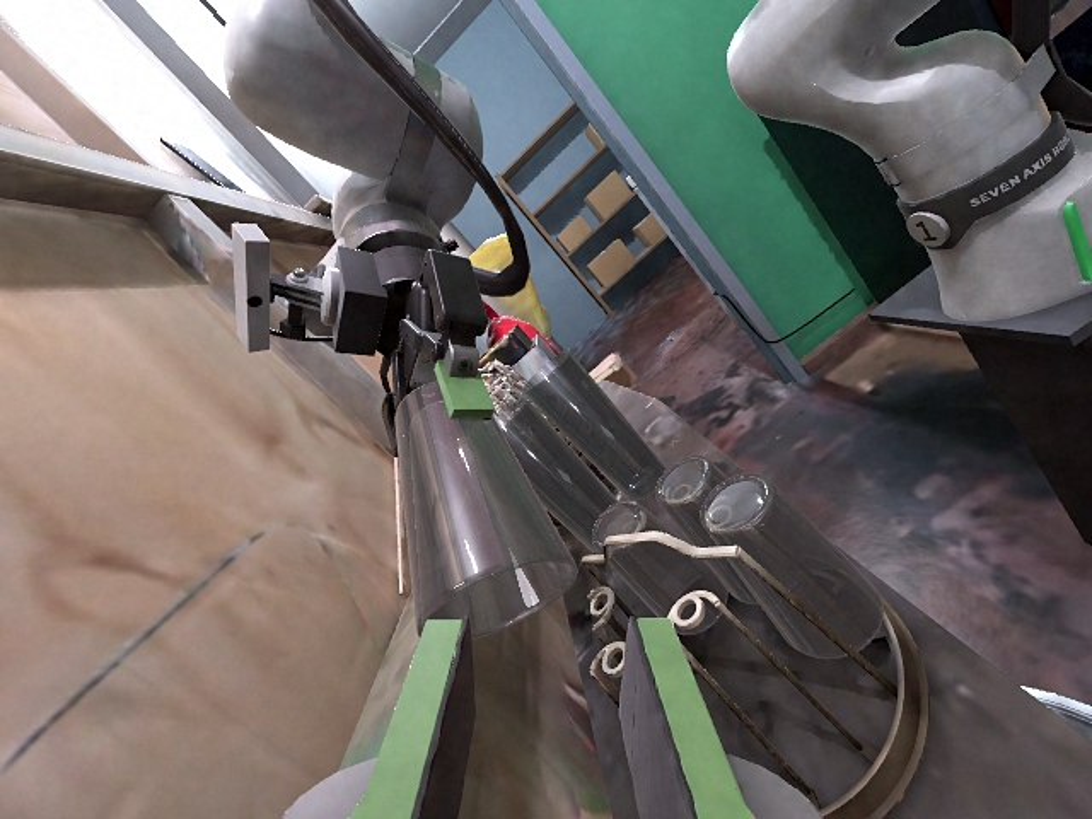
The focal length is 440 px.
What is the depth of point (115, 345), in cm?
43.7
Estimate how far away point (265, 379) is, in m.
0.583
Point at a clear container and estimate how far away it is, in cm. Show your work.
Location: (640, 471)
Opposite edges: (578, 448), (617, 409)
Size in the image = √((617 - 578)² + (448 - 409)²) = 55 px
Actual size ≈ 8.1 cm
Distance = focal length × actual size / size in the image = 440 × 8.1 / 55 = 64.8 cm
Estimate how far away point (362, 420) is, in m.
0.688
